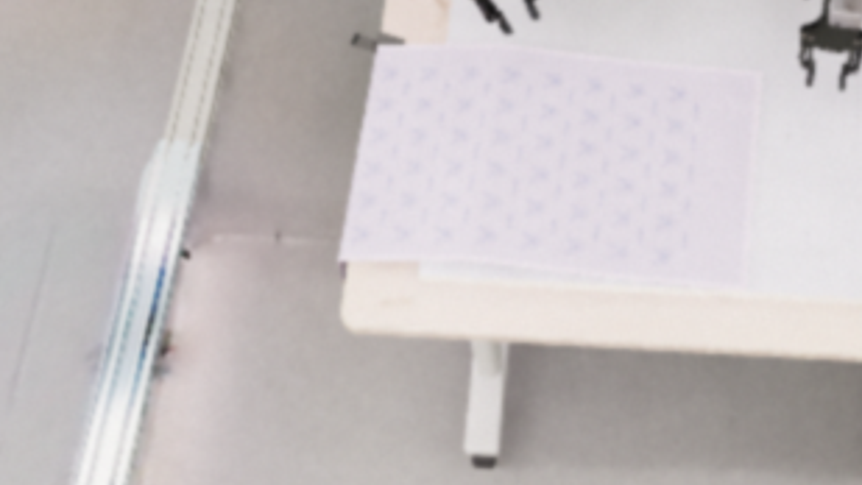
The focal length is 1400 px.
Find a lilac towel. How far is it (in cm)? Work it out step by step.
Location: (439, 112)
Edge pixels: (354, 165), (755, 168)
Apparent size = sqrt((755 - 354)^2 + (168 - 165)^2) = 401 px
Physical size ≈ 56.0 cm
Distance = focal length * physical size / apparent size = 1400 * 56.0 / 401 = 195.5 cm
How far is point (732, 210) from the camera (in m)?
1.915
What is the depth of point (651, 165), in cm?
194.0
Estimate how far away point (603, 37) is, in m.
2.024
